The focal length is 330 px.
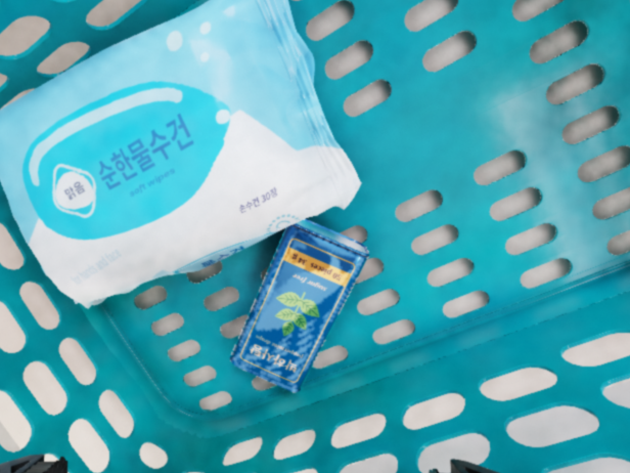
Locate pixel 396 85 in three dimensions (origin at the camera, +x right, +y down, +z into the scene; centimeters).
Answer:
(3.2, -6.6, 14.8)

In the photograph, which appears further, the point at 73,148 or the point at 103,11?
the point at 103,11

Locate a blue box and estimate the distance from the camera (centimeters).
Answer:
(321, 275), 14.7 centimeters

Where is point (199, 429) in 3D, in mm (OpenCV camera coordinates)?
(-70, 112, 185)

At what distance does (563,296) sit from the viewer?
0.554 feet

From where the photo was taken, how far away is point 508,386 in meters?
0.189

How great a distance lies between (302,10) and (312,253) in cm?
10.5

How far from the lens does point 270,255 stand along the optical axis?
6.57 inches

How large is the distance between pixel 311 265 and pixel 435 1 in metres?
0.123

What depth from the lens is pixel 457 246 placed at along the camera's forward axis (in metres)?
0.166

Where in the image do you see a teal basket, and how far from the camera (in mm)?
(461, 115), 151 mm

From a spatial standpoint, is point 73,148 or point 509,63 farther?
point 509,63

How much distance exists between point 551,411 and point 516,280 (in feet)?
0.247

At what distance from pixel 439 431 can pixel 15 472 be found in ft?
0.447

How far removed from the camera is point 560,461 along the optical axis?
0.117 metres

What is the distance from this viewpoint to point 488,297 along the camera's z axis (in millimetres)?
173

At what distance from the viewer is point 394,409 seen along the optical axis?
154 mm

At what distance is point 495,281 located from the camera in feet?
0.558

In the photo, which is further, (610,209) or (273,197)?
(610,209)
